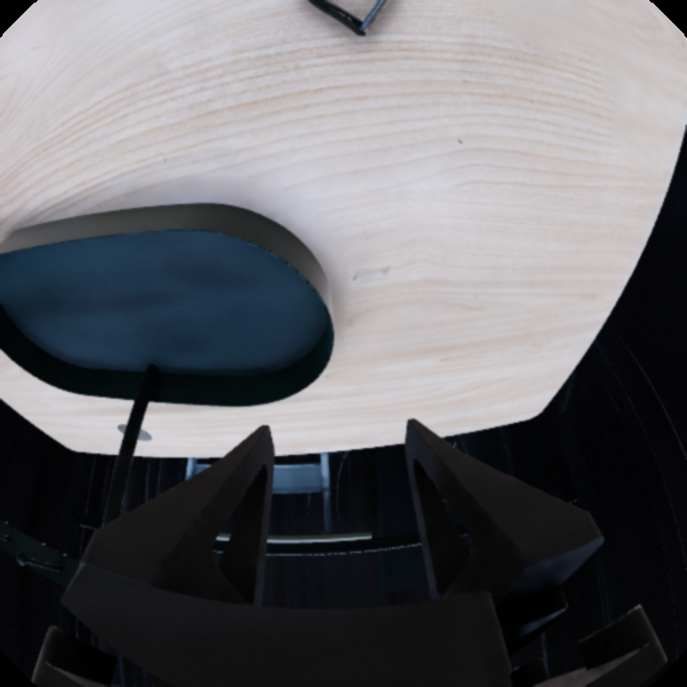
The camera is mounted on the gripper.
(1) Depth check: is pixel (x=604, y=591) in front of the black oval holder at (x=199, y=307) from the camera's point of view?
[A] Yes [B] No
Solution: B
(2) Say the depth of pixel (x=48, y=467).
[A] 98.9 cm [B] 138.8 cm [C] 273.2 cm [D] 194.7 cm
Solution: A
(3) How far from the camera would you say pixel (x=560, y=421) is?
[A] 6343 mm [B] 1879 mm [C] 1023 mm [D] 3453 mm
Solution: C
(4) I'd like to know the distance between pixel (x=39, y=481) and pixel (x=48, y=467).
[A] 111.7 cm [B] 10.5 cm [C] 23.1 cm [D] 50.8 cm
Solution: B
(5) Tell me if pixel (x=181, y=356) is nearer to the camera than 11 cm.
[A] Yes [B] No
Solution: B
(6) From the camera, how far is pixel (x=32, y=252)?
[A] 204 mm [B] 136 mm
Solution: B
